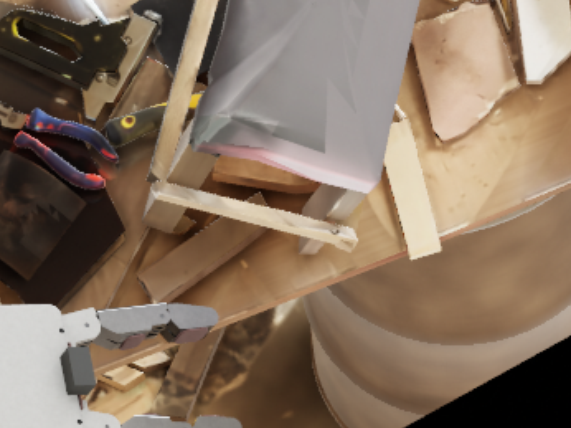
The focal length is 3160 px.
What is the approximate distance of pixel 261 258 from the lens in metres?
3.322

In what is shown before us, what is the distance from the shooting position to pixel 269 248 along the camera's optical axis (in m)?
3.324

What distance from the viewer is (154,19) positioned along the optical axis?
133.27 inches

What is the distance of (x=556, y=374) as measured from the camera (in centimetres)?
142.8

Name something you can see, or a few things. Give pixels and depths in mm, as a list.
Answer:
- wooden stool [312, 68]: 3060 mm
- long whitish board [552, 25]: 3363 mm
- black sandpaper sheet [5, 222]: 3300 mm

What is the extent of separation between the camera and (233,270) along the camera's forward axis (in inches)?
130.70

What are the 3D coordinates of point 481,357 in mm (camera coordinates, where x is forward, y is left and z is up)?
(3702, -229, -168)

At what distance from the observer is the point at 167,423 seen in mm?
3058

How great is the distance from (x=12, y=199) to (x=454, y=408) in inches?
76.70

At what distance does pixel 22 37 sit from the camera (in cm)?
340.8

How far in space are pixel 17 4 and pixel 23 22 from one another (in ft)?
0.117

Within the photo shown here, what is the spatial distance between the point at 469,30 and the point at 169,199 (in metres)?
0.411

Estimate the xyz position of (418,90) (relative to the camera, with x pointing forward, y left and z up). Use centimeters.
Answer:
(336.9, -14.2, 13.2)

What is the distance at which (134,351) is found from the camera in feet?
10.824

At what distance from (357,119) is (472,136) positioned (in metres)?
0.326
